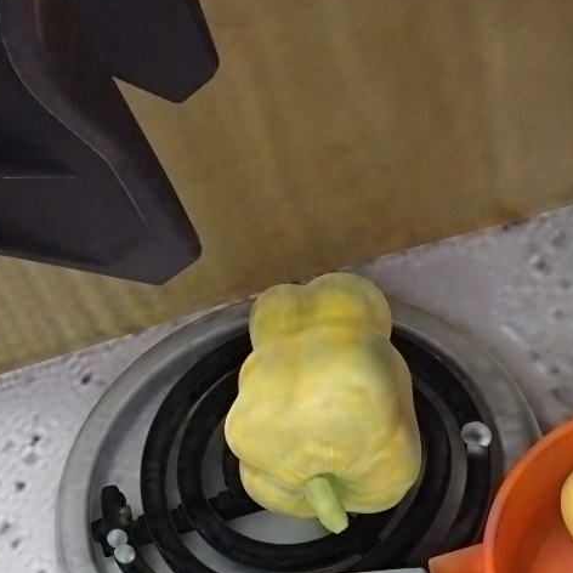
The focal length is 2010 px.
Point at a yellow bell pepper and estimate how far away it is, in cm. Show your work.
Position in the image: (300, 420)
Endpoints: (224, 427), (411, 385)
Span in the image = sqrt((411 - 224)^2 + (427 - 385)^2) = 192 px
Real span ≈ 5.0 cm
Depth = focal length * real span / span in the image = 2010 * 5.0 / 192 = 52.3 cm
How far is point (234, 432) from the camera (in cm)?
48.9
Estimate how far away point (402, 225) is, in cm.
58.6
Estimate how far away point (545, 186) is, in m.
0.585
